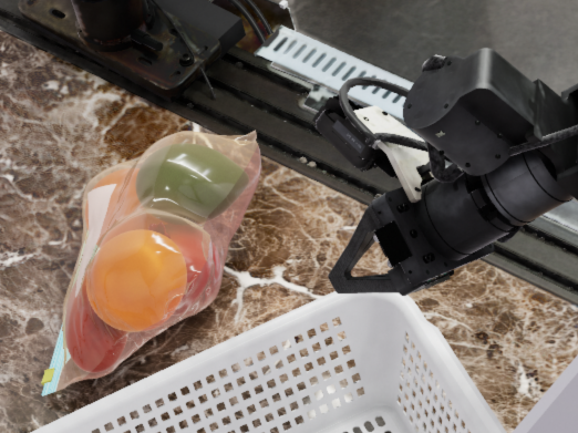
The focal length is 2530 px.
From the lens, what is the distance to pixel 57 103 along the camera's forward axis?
7.322 feet

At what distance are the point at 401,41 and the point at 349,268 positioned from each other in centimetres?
45.9

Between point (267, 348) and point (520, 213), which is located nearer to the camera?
point (520, 213)

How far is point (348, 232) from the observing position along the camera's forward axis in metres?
2.074

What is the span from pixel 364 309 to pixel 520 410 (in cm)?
14.5

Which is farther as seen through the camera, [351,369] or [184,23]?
[184,23]

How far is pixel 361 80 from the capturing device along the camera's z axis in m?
1.783

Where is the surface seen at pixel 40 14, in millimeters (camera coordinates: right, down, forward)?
(-224, -181, 2273)

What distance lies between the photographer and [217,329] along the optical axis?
2.031 metres

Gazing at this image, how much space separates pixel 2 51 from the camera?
2288mm

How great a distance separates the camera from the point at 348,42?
221.1 cm

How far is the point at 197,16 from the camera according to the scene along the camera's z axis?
224.1 cm

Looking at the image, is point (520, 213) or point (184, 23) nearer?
point (520, 213)

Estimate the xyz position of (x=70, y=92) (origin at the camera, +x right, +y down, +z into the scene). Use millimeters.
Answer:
(-194, -110, 2238)

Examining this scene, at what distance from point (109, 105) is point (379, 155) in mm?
516

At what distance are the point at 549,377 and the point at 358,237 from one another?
25.9 cm

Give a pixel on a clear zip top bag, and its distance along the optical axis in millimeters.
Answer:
(220,182), 1988 millimeters

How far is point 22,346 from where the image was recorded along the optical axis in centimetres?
205.6
